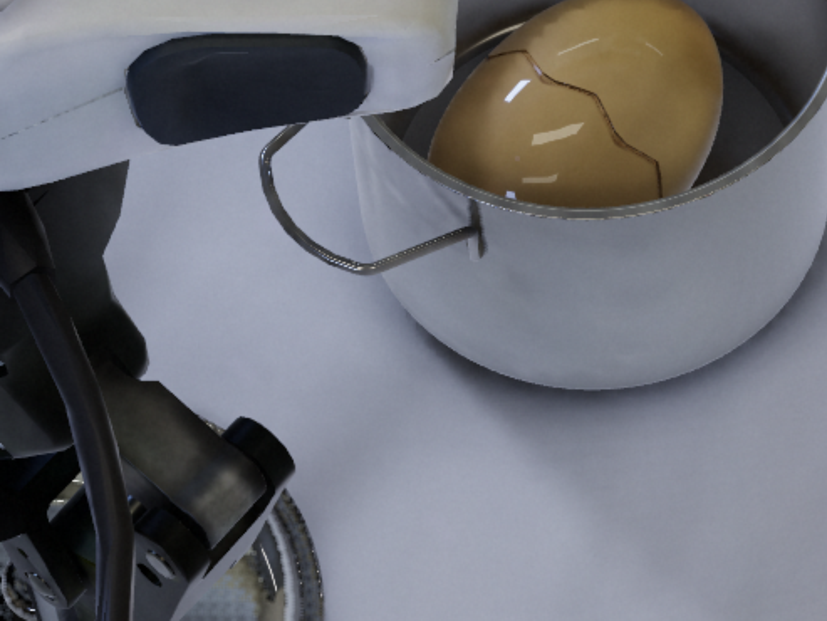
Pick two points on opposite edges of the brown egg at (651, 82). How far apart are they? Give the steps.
True span ~ 3.8 cm
Endpoints: (554, 5), (716, 134)
Span in the image = sqrt((716 - 554)**2 + (134 - 5)**2) = 207 px
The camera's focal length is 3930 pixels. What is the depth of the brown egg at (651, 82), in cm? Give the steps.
Distance from the camera = focal length * true span / span in the image = 3930 * 3.8 / 207 = 72.1 cm
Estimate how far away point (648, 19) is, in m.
0.721
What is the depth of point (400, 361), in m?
0.734
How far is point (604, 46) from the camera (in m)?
0.715
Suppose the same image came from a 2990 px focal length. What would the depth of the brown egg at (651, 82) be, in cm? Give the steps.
Distance from the camera = focal length * true span / span in the image = 2990 * 3.8 / 207 = 54.9 cm
